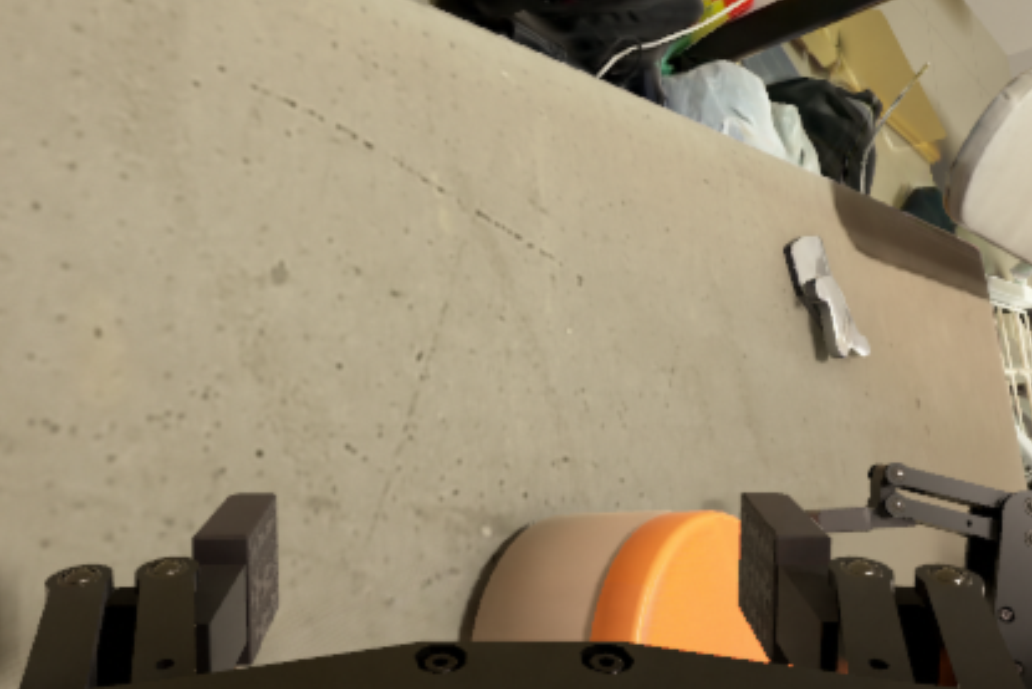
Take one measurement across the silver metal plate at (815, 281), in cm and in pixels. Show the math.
Real size ≈ 6.4 cm
Edges: (795, 237), (848, 355)
Size in pixels = √((848 − 795)² + (355 − 237)²) = 129 px
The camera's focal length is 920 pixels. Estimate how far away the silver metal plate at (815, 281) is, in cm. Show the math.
Distance from the camera = focal length × real size ÷ size in pixels = 920 × 6.4 ÷ 129 = 45.6 cm
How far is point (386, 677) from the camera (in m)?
0.084
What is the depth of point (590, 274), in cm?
34.7
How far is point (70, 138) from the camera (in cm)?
21.6
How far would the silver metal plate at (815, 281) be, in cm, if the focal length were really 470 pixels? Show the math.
Distance from the camera = focal length × real size ÷ size in pixels = 470 × 6.4 ÷ 129 = 23.3 cm
